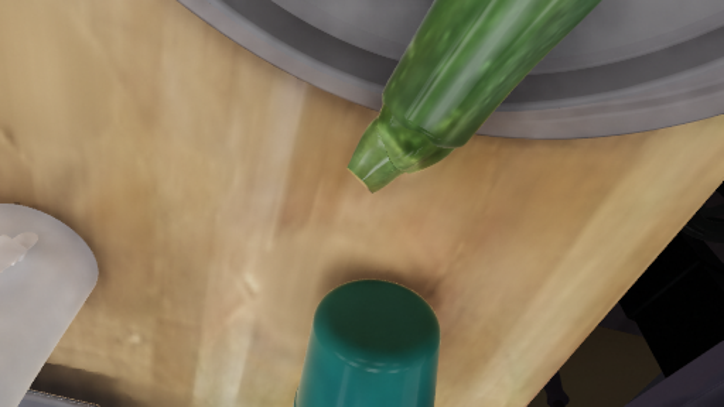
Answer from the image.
how far away is the long green zucchini seen at (416, 98) from the camera in this shot
Answer in mm. Leave out the unit.

137

What's the depth of the surface at (533, 118) in this frame? Answer in mm. Leave out the unit.

169

Can you tell how far the surface at (407, 65) is from the camera? Answer in mm. Leave out the unit.

139

Are the camera and the surface at (516, 28) separated by more than 70 mm? Return a boolean.

True

What depth would a depth sensor at the camera report for the surface at (364, 363)? Answer in mm. Leave out the unit.

183

